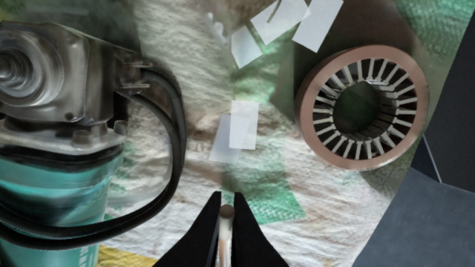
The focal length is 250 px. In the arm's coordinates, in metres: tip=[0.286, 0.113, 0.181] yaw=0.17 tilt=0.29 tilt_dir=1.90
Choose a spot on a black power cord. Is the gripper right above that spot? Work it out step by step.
Black power cord: pixel (125, 73)
Going straight down, the gripper lands at: (236, 140)
Error right in the picture ≈ -0.084 m
Error up in the picture ≈ 0.049 m
Picture right, in the arm's axes = (cos(yaw), sin(yaw)) = (cos(0.17), sin(0.17)) = (0.986, 0.169)
Picture up, in the arm's axes = (-sin(yaw), cos(yaw)) = (-0.169, 0.986)
Move = error right · picture right + error up · picture up = -0.084 · (0.986, 0.169) + 0.049 · (-0.169, 0.986) = (-0.091, 0.034) m
Goal = tip + move = (0.286, 0.113) + (-0.091, 0.034) = (0.195, 0.147) m
Length of the move = √((-0.091)² + 0.034²) = 0.097 m
Lined up (within 0.02 m)? 0.097 ≥ 0.02, so no
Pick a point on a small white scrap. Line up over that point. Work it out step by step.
Small white scrap: pixel (243, 41)
Going straight down, the gripper lands at: (236, 140)
Error right in the picture ≈ 0.000 m
Error up in the picture ≈ 0.079 m
Picture right, in the arm's axes = (cos(yaw), sin(yaw)) = (cos(0.17), sin(0.17)) = (0.986, 0.169)
Picture up, in the arm's axes = (-sin(yaw), cos(yaw)) = (-0.169, 0.986)
Move = error right · picture right + error up · picture up = 0.000 · (0.986, 0.169) + 0.079 · (-0.169, 0.986) = (-0.013, 0.078) m
Goal = tip + move = (0.286, 0.113) + (-0.013, 0.078) = (0.273, 0.191) m
Length of the move = √((-0.013)² + 0.078²) = 0.079 m
Lined up to begin with (within 0.02 m)? 0.079 ≥ 0.02, so no
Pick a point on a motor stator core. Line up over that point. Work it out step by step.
Motor stator core: pixel (369, 64)
Going straight down, the gripper lands at: (236, 140)
Error right in the picture ≈ 0.089 m
Error up in the picture ≈ 0.067 m
Picture right, in the arm's axes = (cos(yaw), sin(yaw)) = (cos(0.17), sin(0.17)) = (0.986, 0.169)
Picture up, in the arm's axes = (-sin(yaw), cos(yaw)) = (-0.169, 0.986)
Move = error right · picture right + error up · picture up = 0.089 · (0.986, 0.169) + 0.067 · (-0.169, 0.986) = (0.076, 0.081) m
Goal = tip + move = (0.286, 0.113) + (0.076, 0.081) = (0.362, 0.194) m
Length of the move = √(0.076² + 0.081²) = 0.111 m
Lined up to begin with (within 0.02 m)? 0.111 ≥ 0.02, so no
